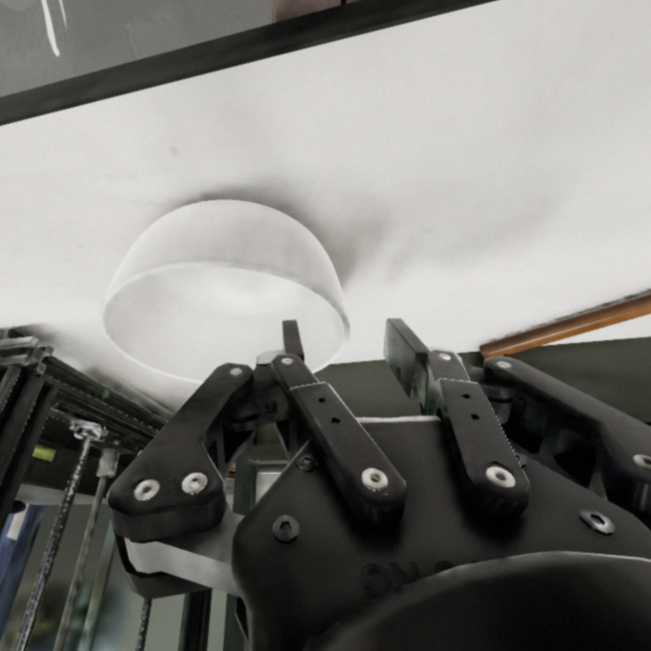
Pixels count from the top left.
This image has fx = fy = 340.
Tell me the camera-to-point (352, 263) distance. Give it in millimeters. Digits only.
194
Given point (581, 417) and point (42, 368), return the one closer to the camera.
point (581, 417)
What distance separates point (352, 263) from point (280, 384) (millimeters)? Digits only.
103
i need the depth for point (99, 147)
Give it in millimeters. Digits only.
117
